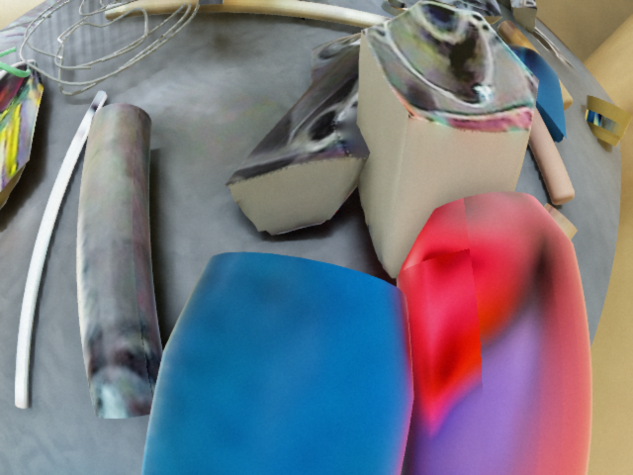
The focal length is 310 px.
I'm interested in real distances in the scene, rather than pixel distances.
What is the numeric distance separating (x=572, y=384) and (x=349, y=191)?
114 millimetres

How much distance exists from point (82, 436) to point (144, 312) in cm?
9.0

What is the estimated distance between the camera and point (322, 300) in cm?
6.7

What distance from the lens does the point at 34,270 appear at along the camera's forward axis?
0.370ft

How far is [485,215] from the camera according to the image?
0.09 meters

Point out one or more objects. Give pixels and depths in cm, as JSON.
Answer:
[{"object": "peach handle", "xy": [553, 171], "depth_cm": 20.6}, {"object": "white rod", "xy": [22, 371], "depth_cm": 9.6}, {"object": "mottled grey cylinder", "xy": [116, 163], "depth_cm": 10.8}]

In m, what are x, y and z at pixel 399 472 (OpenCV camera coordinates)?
(0.022, 0.063, 0.065)

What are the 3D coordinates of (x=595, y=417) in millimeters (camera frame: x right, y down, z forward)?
(236, 152, 152)

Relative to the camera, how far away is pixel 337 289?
0.229 ft

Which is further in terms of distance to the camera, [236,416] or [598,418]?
[598,418]

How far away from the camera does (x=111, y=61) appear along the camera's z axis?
6.72 inches

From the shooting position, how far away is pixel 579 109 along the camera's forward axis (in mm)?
324

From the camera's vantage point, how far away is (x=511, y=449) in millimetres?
62

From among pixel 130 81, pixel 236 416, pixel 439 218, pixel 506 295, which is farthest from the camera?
pixel 130 81

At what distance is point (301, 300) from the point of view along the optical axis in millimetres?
67

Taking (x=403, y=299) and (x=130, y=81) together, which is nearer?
(x=403, y=299)

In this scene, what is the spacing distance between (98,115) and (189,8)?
14.2 centimetres

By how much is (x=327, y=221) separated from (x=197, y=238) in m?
0.07
